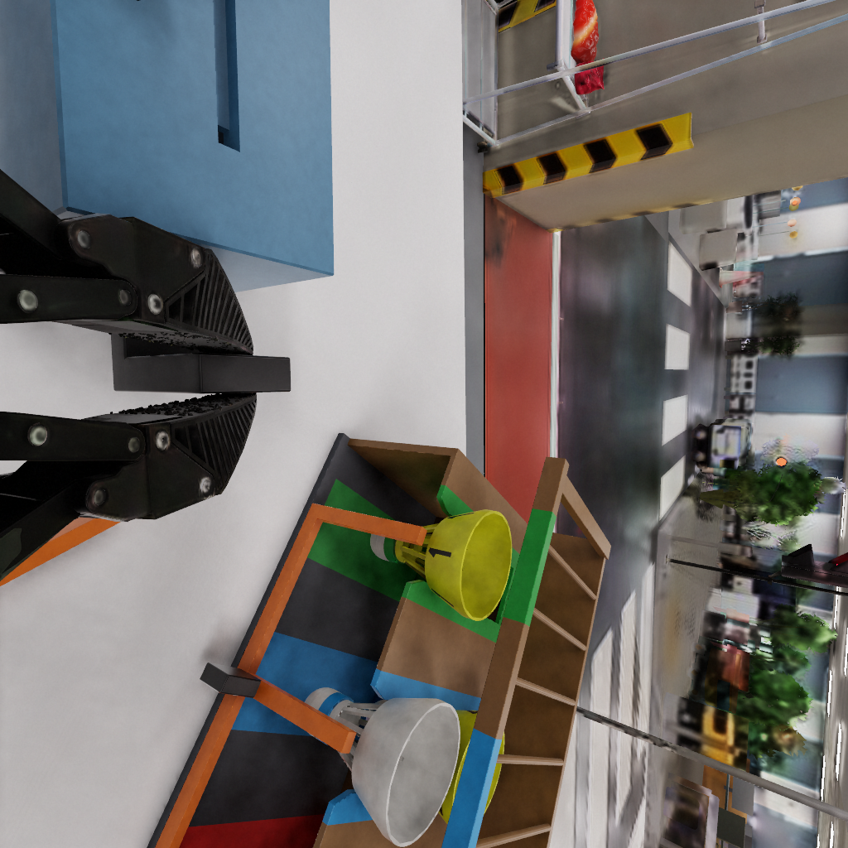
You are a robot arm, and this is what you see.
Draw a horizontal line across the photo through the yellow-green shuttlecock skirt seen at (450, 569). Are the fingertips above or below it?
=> The fingertips appear above the yellow-green shuttlecock skirt seen at (450, 569) in the photo.
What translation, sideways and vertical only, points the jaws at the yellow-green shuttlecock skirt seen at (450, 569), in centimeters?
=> Roughly 8.0 centimeters right and 10.9 centimeters down.
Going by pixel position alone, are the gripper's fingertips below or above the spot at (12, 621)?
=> In the frame, the gripper's fingertips are above the spot at (12, 621).
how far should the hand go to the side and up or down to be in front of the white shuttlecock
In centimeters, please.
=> I'd say 6.1 centimeters right and 21.2 centimeters down.
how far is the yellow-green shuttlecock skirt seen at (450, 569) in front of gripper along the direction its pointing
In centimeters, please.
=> It's 8.0 centimeters.
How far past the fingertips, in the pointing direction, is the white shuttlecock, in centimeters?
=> About 8.0 centimeters, forward only.
